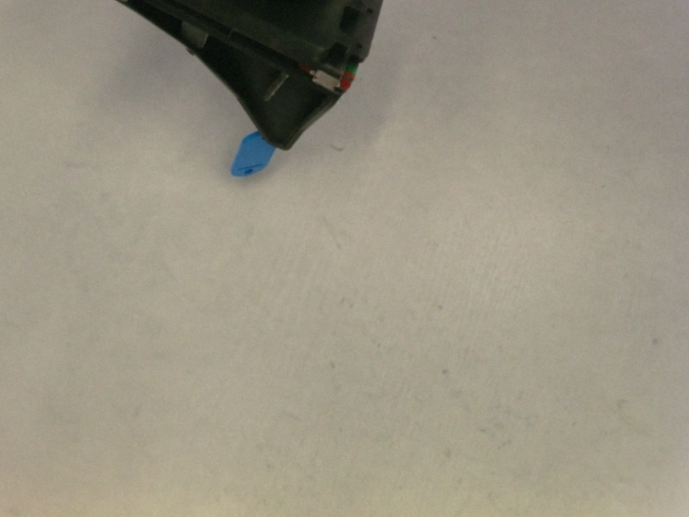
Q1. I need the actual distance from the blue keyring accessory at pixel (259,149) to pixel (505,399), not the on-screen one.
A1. 196 millimetres

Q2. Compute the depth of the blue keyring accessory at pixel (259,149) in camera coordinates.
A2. 334 millimetres

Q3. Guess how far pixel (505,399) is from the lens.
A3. 357 millimetres

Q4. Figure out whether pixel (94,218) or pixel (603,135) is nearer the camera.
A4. pixel (94,218)

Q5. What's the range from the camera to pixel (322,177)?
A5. 387 millimetres

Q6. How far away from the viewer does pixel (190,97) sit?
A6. 393 millimetres

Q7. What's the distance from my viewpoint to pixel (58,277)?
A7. 344 millimetres

